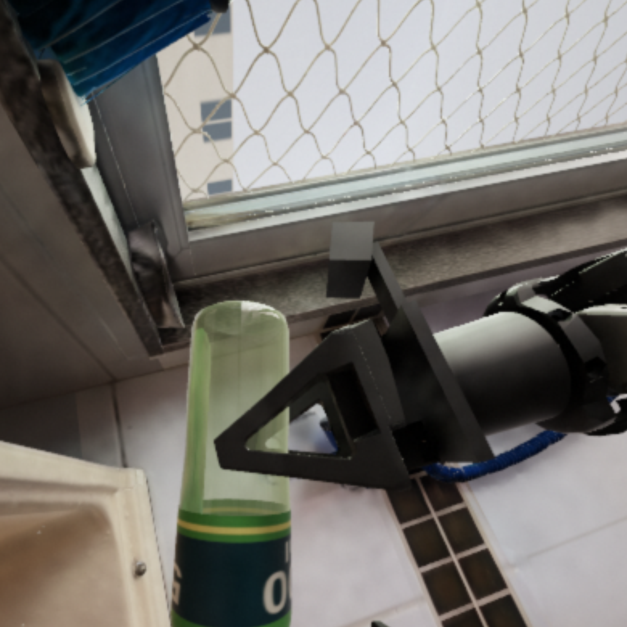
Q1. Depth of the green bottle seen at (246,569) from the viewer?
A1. Roughly 108 mm.

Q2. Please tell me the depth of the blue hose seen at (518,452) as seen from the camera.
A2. Roughly 422 mm.

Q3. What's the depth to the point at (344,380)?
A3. Roughly 133 mm.

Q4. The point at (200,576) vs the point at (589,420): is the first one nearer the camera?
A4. Yes.

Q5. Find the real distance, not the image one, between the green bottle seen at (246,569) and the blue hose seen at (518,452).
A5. Roughly 424 mm.

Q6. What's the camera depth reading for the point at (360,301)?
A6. Roughly 418 mm.

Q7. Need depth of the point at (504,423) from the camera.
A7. Roughly 155 mm.

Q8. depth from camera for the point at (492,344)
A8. Roughly 160 mm.

